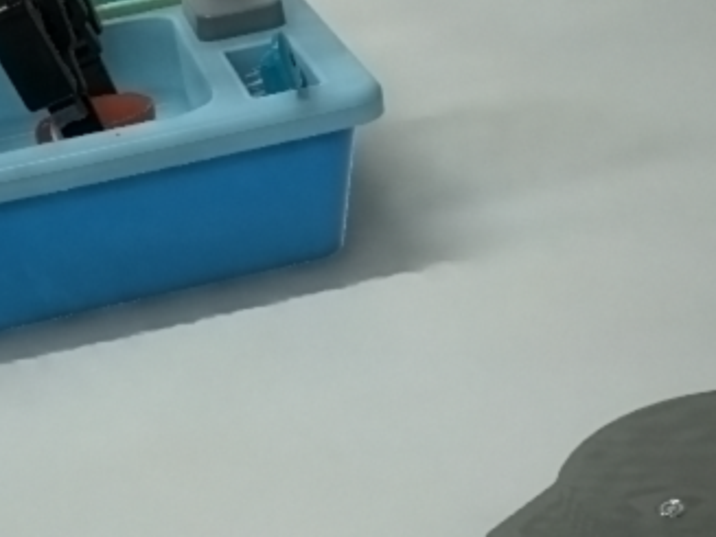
Q: Compute the depth of the surface at <465, 189> in camera coordinates. Tell me briefly.
A: Somewhere near 88.9 centimetres.
Q: how far away is the surface at <555, 421> from the surface at <465, 189>
Tell me briefly.
A: Around 26.2 centimetres.
Q: Between the grey toy faucet near <224, 9> and the surface at <90, 356>, which is nearer the lens? Answer in a sentence.
A: Pretty sure it's the surface at <90, 356>.
Q: Calculate the distance from the grey toy faucet near <224, 9> to the surface at <71, 478>. Tell me briefly.
A: Around 32.9 centimetres, point to point.
Q: Now determine: the surface at <55, 204> or the surface at <555, 421>, which is farther from the camera? Answer in a sentence.
A: The surface at <55, 204> lies farther out.
Q: Report the depth value at the surface at <489, 185>. Answer in a sentence.
A: That's 89.0 centimetres.
